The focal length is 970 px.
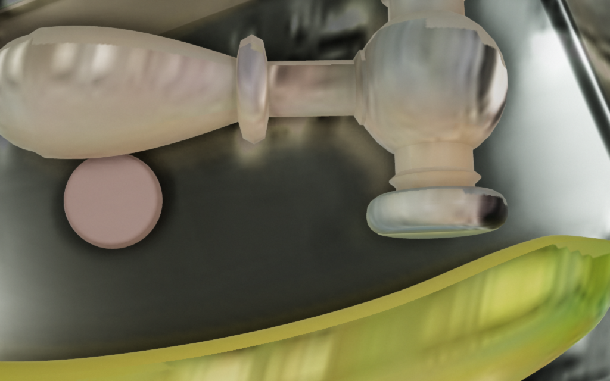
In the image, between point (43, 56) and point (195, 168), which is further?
point (195, 168)

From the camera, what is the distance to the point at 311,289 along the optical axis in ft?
0.86

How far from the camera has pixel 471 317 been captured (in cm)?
23.0

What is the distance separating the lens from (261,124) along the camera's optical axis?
238 mm

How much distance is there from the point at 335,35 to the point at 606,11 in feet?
0.24

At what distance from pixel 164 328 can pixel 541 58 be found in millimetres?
128

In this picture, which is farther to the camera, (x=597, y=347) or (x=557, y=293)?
(x=597, y=347)

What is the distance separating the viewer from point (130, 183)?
25.0cm

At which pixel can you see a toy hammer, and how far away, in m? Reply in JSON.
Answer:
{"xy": [413, 84], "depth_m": 0.230}

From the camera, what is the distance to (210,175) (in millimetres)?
263

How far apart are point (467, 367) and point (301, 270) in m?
0.06

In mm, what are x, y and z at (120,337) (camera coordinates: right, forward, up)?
(-49, 256, -39)

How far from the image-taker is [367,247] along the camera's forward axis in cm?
26.3

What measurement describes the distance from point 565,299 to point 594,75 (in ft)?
0.23

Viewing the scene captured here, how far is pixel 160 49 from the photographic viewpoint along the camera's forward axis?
9.29 inches

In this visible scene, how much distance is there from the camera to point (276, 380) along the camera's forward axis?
225 millimetres

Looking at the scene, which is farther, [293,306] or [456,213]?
[293,306]

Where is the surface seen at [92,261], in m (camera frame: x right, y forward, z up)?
(-0.056, 0.258, -0.019)
